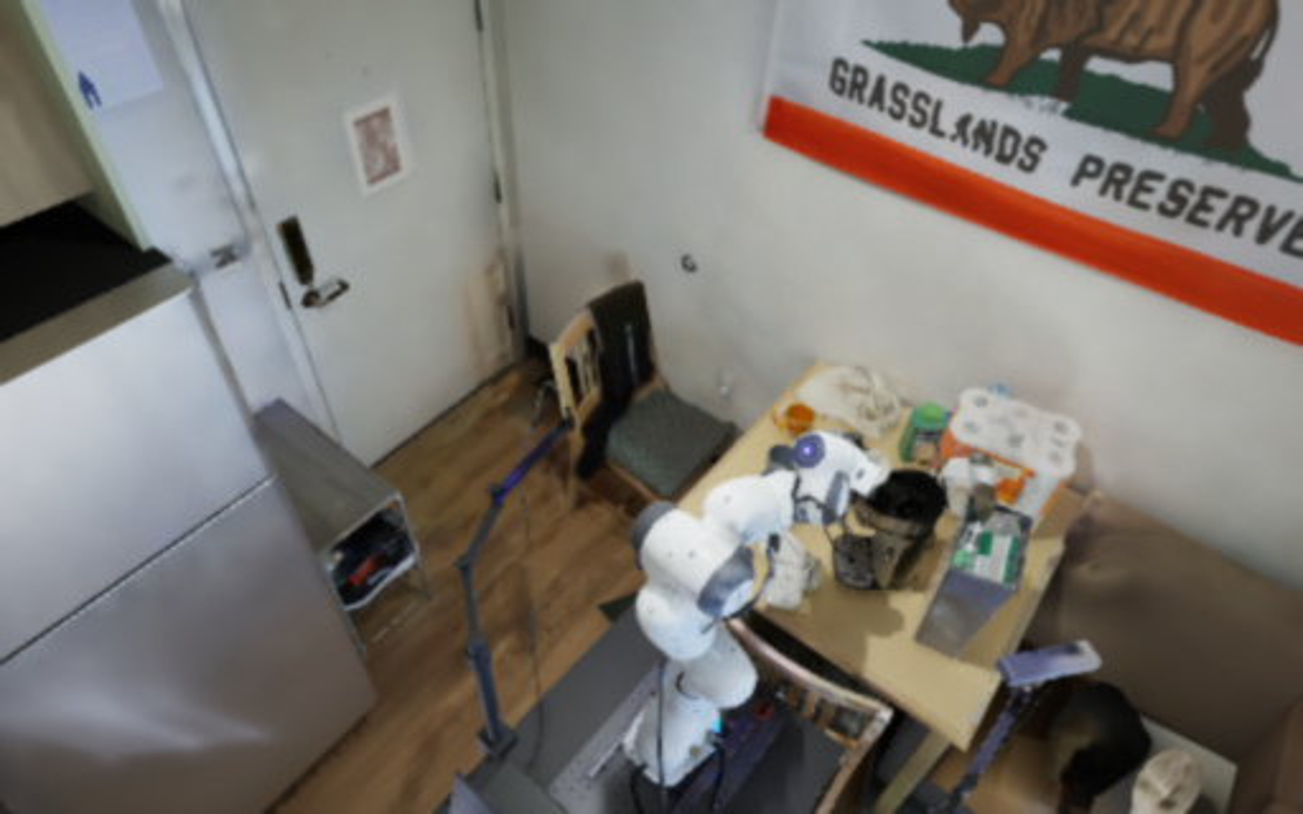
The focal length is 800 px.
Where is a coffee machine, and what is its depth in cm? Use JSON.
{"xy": [894, 553], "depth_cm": 194.4}
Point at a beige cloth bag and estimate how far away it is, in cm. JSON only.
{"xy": [848, 398], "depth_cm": 244.7}
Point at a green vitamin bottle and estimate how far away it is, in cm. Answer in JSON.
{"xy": [909, 448], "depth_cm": 233.2}
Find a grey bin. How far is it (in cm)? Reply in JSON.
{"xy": [963, 604], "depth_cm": 178.5}
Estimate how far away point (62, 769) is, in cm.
157.7
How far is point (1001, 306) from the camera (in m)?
2.152
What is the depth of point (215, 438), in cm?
149.3
